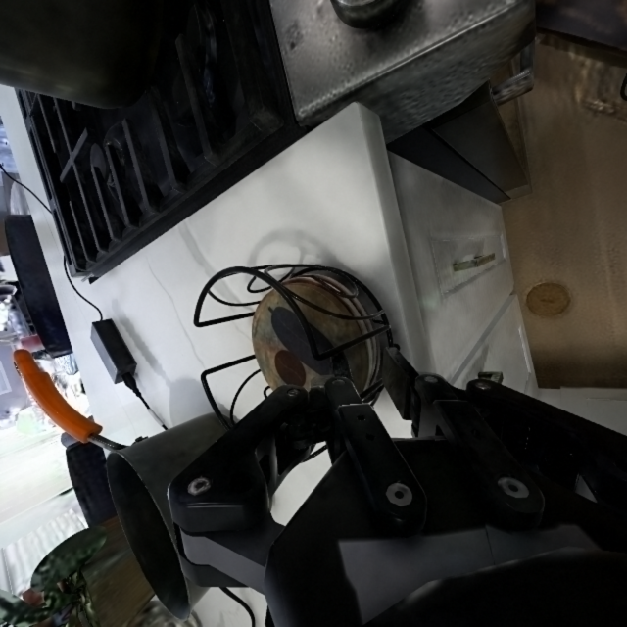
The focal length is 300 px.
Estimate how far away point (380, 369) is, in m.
0.216
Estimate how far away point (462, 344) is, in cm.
35.1
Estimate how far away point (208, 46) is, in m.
0.271
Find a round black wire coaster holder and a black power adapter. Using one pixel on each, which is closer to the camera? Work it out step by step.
Round black wire coaster holder: pixel (304, 322), depth ≈ 14.1 cm
Black power adapter: pixel (120, 360), depth ≈ 50.6 cm
Comparison: 14.1 < 50.6
Closer: round black wire coaster holder
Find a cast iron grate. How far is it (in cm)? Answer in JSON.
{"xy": [264, 119], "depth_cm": 20.5}
